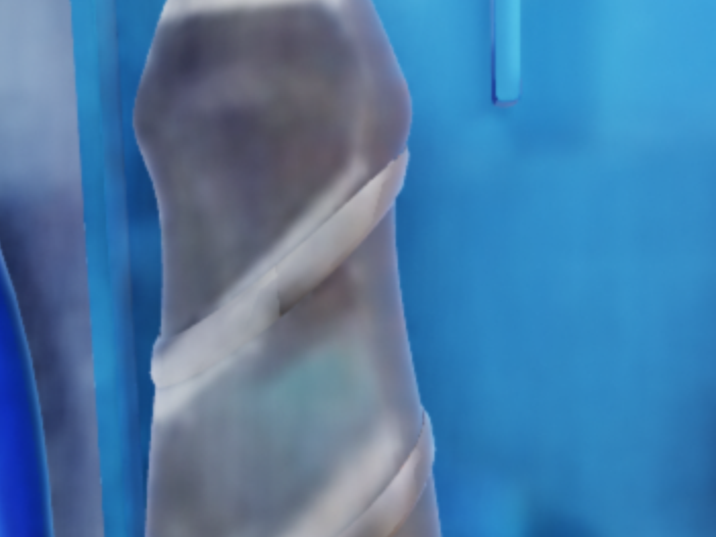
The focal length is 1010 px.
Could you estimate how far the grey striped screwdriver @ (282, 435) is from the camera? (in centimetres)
7.0
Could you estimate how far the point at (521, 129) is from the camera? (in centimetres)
10.4
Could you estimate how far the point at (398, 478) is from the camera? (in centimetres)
7.3
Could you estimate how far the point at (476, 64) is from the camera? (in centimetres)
10.4
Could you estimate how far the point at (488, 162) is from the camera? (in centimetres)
10.5
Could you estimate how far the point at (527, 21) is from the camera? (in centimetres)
10.4
